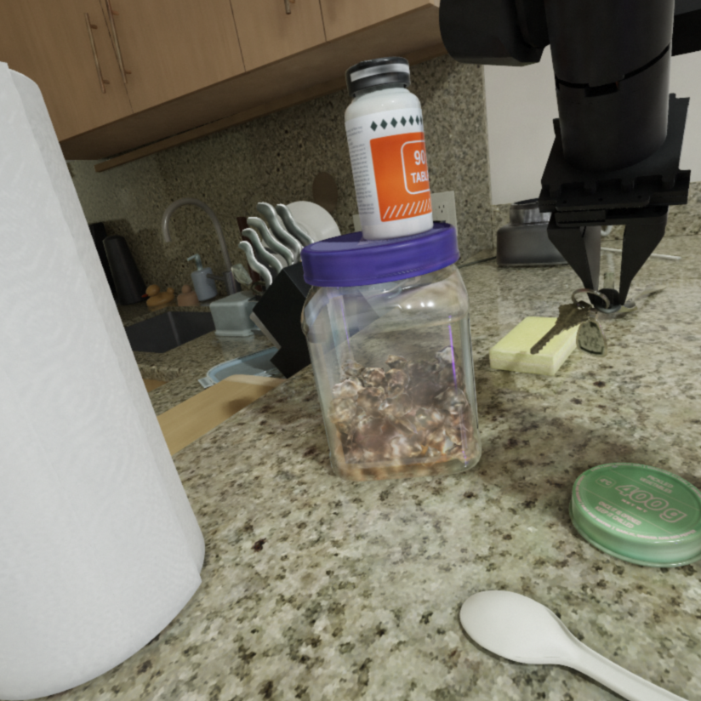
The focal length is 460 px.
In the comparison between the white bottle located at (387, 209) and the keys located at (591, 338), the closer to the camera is the white bottle.
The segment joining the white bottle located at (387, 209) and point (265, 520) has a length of 23 cm.
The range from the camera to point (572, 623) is 22 cm.
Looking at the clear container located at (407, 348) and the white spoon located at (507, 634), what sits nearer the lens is the white spoon.
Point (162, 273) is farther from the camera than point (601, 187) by 164 cm.
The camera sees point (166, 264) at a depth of 188 cm.
